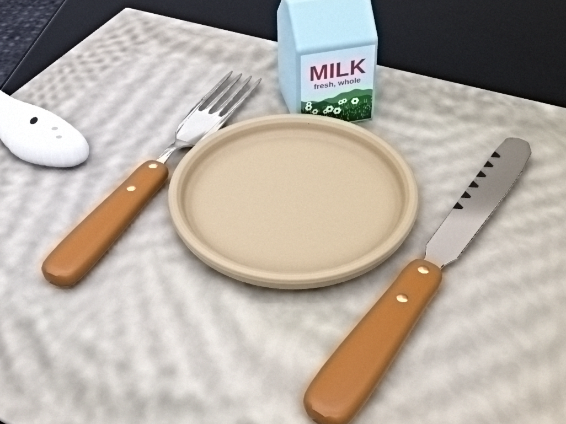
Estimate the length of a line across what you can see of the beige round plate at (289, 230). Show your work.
Physical size ≈ 12.3 cm
Edges: (167, 201), (419, 201)
Size in the image = 419 - 167 = 252 px
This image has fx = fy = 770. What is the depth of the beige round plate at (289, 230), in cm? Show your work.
Depth = focal length × physical size / size in the image = 770 × 12.3 / 252 = 37.6 cm
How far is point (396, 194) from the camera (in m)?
0.387
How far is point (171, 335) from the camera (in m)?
0.332
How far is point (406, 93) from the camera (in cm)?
47.2
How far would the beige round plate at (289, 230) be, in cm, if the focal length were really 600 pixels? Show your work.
Depth = focal length × physical size / size in the image = 600 × 12.3 / 252 = 29.3 cm
